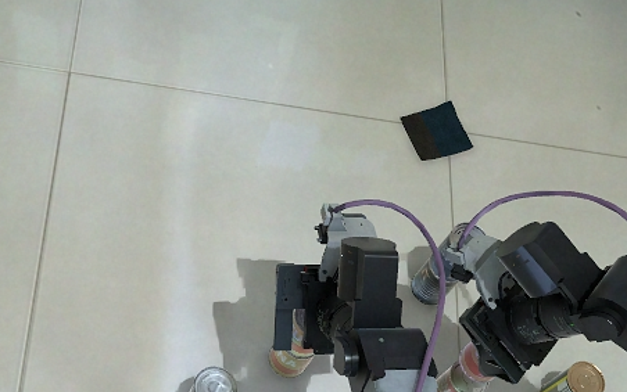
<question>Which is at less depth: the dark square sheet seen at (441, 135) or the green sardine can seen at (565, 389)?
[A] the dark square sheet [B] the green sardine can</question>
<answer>[B]</answer>
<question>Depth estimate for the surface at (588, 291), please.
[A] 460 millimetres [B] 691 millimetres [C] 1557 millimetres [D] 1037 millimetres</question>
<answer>[D]</answer>
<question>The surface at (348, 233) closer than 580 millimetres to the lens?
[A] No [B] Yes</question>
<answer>[A]</answer>
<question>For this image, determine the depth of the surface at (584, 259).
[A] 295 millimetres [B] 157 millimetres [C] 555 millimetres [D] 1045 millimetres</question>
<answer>[D]</answer>
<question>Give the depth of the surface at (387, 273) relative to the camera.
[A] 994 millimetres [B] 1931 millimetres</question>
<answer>[A]</answer>
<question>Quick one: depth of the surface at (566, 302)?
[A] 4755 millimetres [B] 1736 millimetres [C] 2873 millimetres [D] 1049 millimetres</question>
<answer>[D]</answer>
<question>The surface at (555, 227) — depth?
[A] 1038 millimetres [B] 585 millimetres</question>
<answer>[A]</answer>
